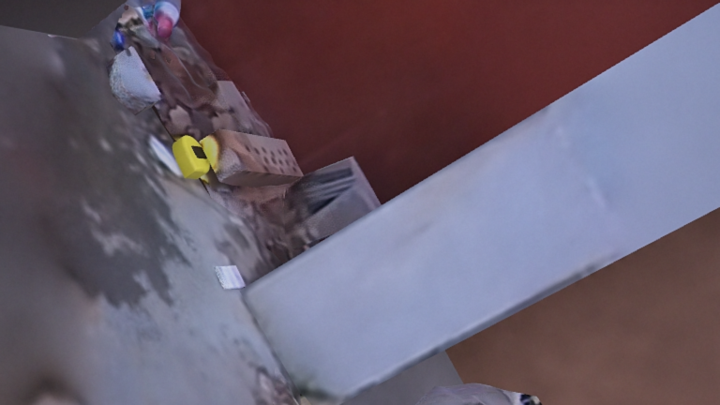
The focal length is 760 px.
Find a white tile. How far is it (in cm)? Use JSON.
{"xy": [235, 282], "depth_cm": 130.8}
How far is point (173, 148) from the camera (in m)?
1.365
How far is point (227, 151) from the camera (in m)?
1.375
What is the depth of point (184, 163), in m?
1.350
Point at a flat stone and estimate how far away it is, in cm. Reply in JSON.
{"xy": [125, 78], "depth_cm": 129.4}
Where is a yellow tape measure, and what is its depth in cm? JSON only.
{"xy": [198, 167], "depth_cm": 135.1}
